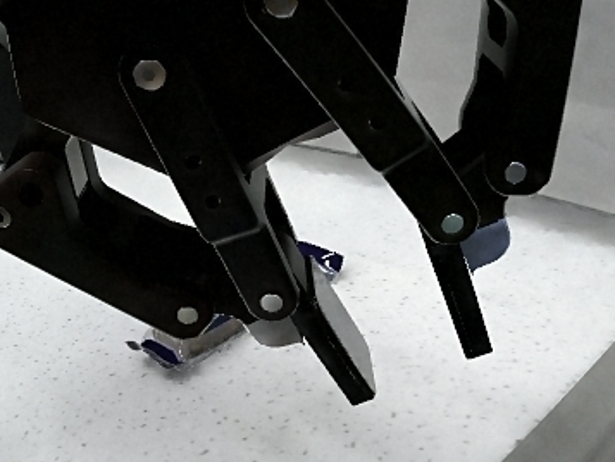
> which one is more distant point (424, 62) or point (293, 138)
point (424, 62)
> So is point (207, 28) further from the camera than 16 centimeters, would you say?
no
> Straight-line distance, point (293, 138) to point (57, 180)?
5 centimeters
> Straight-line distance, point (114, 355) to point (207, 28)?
29 centimeters
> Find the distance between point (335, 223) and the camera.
53 centimeters
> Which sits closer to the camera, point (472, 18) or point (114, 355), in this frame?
point (114, 355)
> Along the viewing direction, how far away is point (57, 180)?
12 centimeters
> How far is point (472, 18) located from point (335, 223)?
24 centimeters
